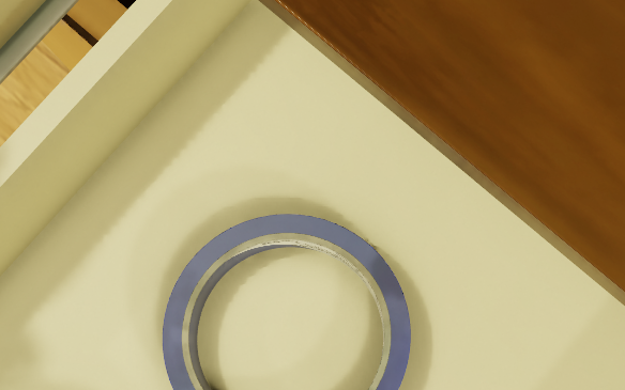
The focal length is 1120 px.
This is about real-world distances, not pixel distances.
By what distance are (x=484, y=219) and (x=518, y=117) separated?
0.123 metres

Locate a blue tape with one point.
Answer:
(300, 230)

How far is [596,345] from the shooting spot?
45.4 centimetres

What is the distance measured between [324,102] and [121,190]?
93mm

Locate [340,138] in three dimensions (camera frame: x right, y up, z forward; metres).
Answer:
(0.012, 0.024, 0.474)

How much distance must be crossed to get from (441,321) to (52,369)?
0.160 m

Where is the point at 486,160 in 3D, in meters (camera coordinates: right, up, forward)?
(0.054, 0.011, 0.345)

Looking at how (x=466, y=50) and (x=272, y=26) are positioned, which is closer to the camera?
(x=466, y=50)

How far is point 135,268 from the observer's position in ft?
1.537

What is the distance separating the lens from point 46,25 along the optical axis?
46.6 centimetres

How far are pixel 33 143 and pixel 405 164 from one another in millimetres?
153

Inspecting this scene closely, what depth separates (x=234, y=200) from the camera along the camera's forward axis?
47.1cm

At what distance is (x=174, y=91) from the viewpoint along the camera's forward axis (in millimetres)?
481

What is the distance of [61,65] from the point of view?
1498 millimetres

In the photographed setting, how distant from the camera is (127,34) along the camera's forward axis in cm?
41.2

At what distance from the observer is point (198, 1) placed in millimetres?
436

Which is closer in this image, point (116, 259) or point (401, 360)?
point (401, 360)

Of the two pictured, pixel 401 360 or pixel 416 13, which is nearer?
pixel 416 13
